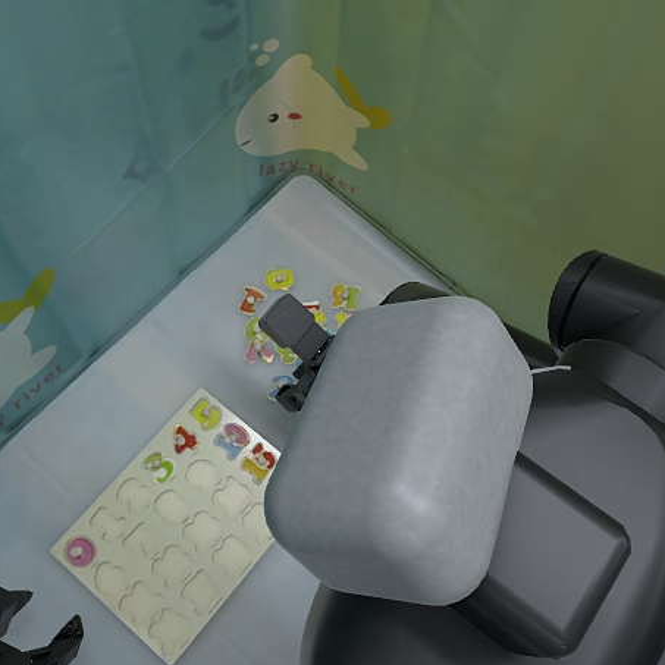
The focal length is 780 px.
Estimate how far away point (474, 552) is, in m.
0.36
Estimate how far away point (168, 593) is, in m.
1.01
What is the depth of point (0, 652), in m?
0.80
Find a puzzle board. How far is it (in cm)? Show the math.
Position in the image: (204, 546)
Edges: (126, 468), (243, 576)
Size in pixels = sqrt((243 - 126)^2 + (576 - 468)^2) = 159 px
True size: about 21.7 cm
Depth = focal length * true size / size in pixels = 780 * 21.7 / 159 = 106.5 cm
